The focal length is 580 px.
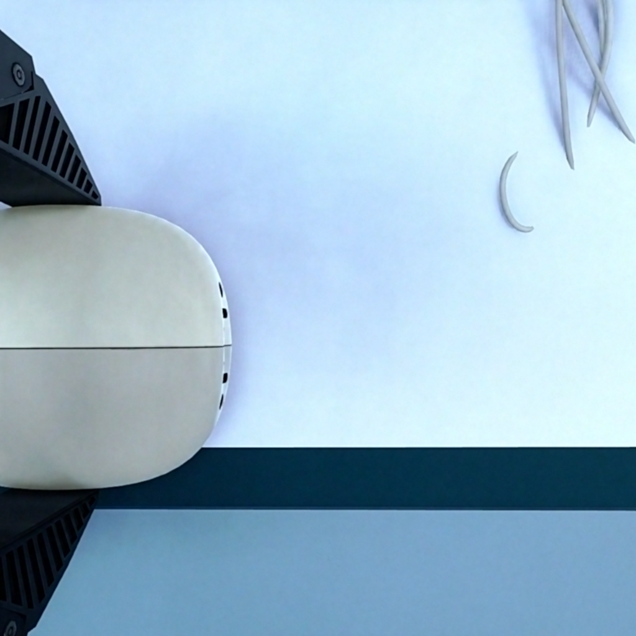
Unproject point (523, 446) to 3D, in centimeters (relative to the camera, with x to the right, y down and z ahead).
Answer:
(7.6, 4.7, 21.2)

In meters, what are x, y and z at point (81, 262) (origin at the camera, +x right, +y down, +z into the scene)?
(-0.069, -0.016, 0.168)

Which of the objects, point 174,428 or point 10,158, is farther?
point 174,428

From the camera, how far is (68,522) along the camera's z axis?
0.164 meters

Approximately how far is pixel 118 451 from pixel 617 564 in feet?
0.577

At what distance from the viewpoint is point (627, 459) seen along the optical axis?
0.690 feet

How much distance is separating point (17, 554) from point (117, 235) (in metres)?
0.088

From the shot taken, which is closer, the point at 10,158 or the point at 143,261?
the point at 10,158

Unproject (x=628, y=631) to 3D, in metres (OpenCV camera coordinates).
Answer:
(0.110, 0.111, 0.204)

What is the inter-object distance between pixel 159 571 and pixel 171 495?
2.7 centimetres

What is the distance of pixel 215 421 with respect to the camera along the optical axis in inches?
6.97

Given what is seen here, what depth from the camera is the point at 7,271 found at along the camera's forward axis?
0.554 feet

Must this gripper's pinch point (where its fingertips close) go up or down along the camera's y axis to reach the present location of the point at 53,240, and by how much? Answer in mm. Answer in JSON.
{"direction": "up", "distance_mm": 33}

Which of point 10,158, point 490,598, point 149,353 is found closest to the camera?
point 10,158

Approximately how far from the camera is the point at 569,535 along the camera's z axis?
206 millimetres

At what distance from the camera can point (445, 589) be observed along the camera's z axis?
0.207m

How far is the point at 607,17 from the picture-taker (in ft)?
0.693

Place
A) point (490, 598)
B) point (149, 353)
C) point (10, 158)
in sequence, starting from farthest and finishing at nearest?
1. point (490, 598)
2. point (149, 353)
3. point (10, 158)

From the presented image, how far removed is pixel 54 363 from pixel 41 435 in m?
0.022

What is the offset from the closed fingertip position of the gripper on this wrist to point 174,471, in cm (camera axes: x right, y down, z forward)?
(2.9, 4.8, 1.6)

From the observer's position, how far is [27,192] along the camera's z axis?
0.166 meters

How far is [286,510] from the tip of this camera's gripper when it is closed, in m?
0.094

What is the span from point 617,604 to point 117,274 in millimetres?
204

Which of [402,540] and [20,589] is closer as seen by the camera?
[20,589]

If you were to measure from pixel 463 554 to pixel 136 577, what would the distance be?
0.391ft

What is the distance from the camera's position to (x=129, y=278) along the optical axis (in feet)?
0.545
